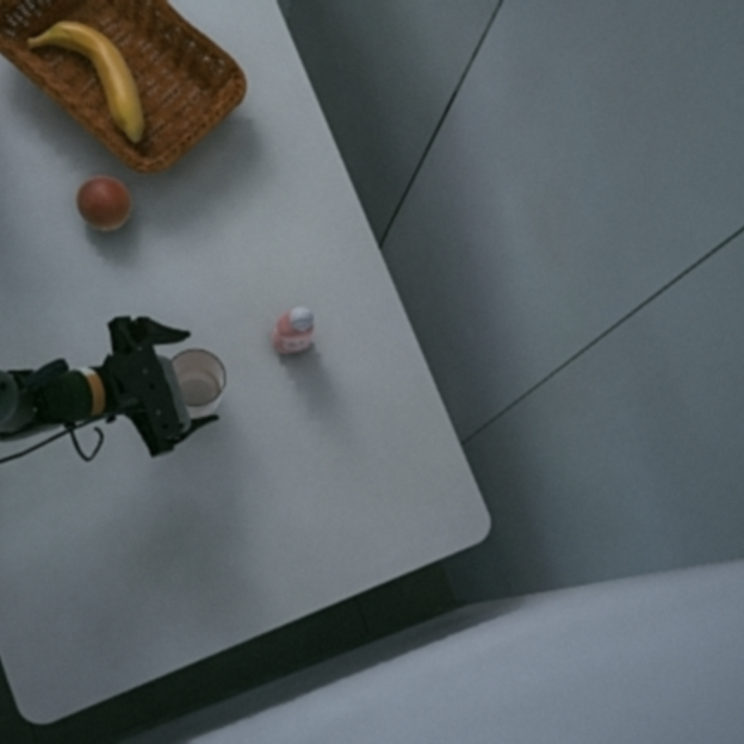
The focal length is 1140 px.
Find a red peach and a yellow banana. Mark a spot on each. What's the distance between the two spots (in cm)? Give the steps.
Red peach: at (100, 198), depth ≈ 138.6 cm
Yellow banana: at (61, 35), depth ≈ 143.0 cm
Gap in the image plane ≈ 22.2 cm
Depth gap = 143.0 - 138.6 = 4.4 cm
Distance = sqrt(gap in the image plane^2 + depth gap^2) = sqrt(22.2^2 + 4.4^2) = 22.6 cm
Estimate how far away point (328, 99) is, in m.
1.96
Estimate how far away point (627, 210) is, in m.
1.09
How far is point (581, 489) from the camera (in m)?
1.40
